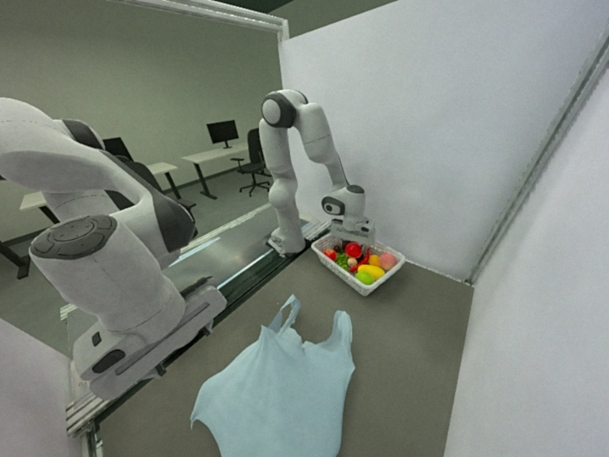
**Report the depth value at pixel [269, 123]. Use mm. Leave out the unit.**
644

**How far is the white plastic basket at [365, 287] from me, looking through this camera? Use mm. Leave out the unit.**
695

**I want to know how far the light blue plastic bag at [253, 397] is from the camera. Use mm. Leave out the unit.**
476

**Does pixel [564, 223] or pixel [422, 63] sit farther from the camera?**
pixel [422, 63]

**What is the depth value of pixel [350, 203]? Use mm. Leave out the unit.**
736

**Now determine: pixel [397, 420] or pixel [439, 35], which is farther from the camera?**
pixel [439, 35]

